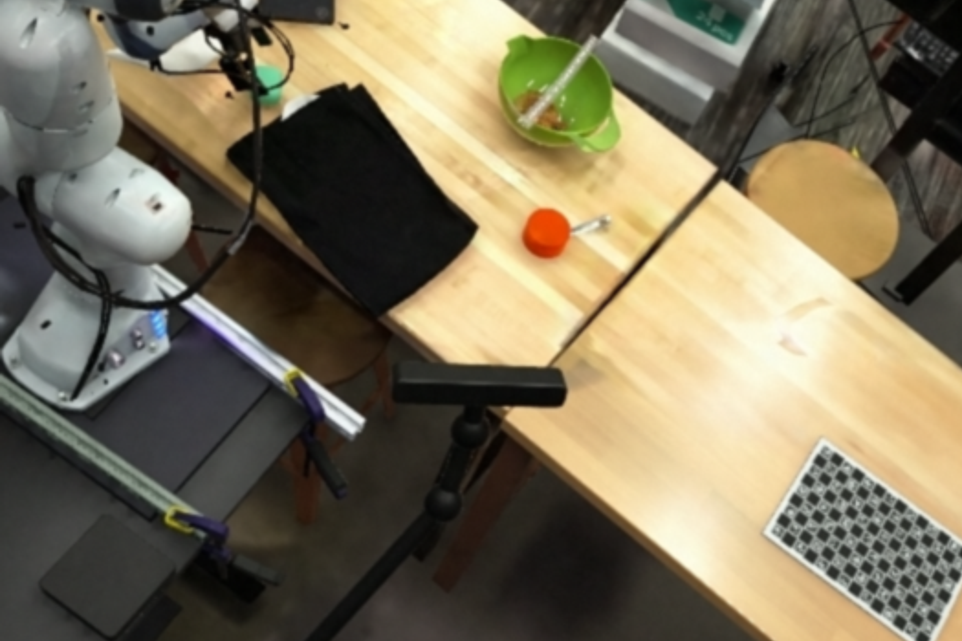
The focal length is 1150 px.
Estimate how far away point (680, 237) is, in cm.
189.1
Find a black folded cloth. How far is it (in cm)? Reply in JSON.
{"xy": [400, 220], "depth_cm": 174.3}
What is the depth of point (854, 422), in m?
1.824
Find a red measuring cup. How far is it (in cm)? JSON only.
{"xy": [537, 239], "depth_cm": 177.5}
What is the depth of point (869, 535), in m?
1.740
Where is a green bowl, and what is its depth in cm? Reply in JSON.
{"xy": [587, 107], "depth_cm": 192.2}
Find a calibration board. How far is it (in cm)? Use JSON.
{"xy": [869, 530], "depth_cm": 174.4}
